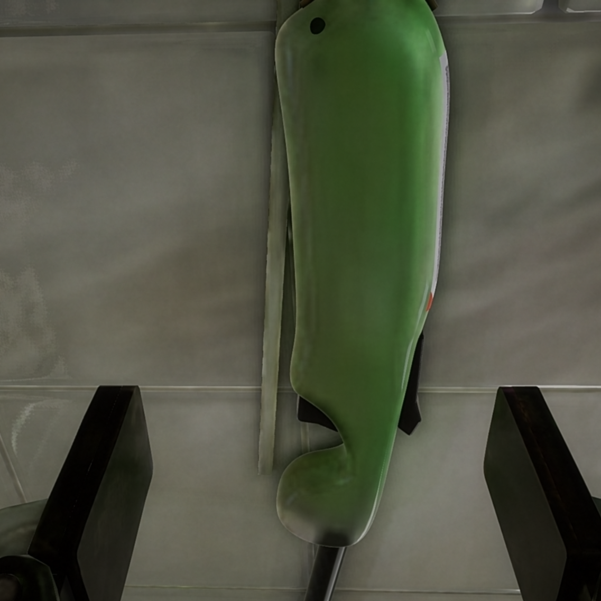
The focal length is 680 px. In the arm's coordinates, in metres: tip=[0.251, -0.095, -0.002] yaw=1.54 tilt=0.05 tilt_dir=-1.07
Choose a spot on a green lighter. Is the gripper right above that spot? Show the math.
Green lighter: pixel (367, 286)
Where the gripper would land: (324, 267)
Offset right in the picture ≈ 0.011 m
Offset up in the picture ≈ -0.005 m
Picture right, in the arm's axes = (cos(yaw), sin(yaw)) = (cos(1.54), sin(1.54)) = (0.031, 1.000)
Picture up, in the arm's axes = (-sin(yaw), cos(yaw)) = (-1.000, 0.031)
Move = offset right × picture right + offset up × picture up = 0.011 × (0.031, 1.000) + (-0.005) × (-1.000, 0.031) = (0.005, 0.011) m
New position = tip + move = (0.251, -0.095) + (0.005, 0.011) = (0.256, -0.084) m
Distance to move = √(0.005² + 0.011²) = 0.012 m
Lined up (within 0.02 m)? 0.012 < 0.02, so yes
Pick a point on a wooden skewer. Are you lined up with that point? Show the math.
Wooden skewer: pixel (267, 425)
Where the gripper would land: (324, 267)
Offset right in the picture ≈ -0.019 m
Offset up in the picture ≈ -0.072 m
Picture right, in the arm's axes = (cos(yaw), sin(yaw)) = (cos(1.54), sin(1.54)) = (0.031, 1.000)
Picture up, in the arm's axes = (-sin(yaw), cos(yaw)) = (-1.000, 0.031)
Move = offset right × picture right + offset up × picture up = -0.019 × (0.031, 1.000) + (-0.072) × (-1.000, 0.031) = (0.071, -0.021) m
New position = tip + move = (0.251, -0.095) + (0.071, -0.021) = (0.322, -0.116) m
Distance to move = √(0.071² + (-0.021)²) = 0.074 m
Lined up (within 0.02 m)? 0.074 ≥ 0.02, so no
